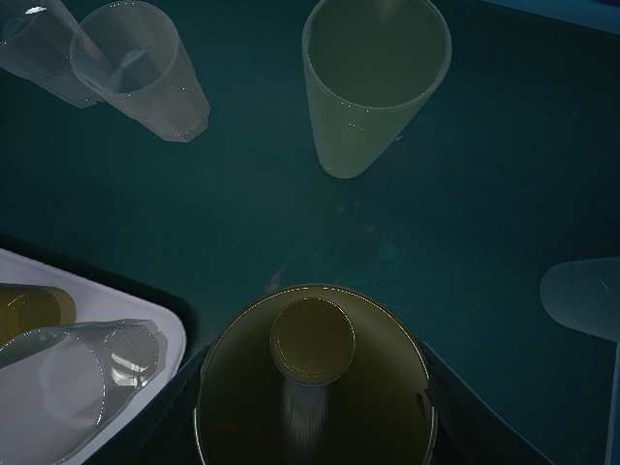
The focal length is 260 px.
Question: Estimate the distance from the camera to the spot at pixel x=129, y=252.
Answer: Approx. 26.9 centimeters.

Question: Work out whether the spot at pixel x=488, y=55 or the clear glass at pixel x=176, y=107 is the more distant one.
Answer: The spot at pixel x=488, y=55.

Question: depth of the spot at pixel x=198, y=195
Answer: Approx. 27.8 centimeters.

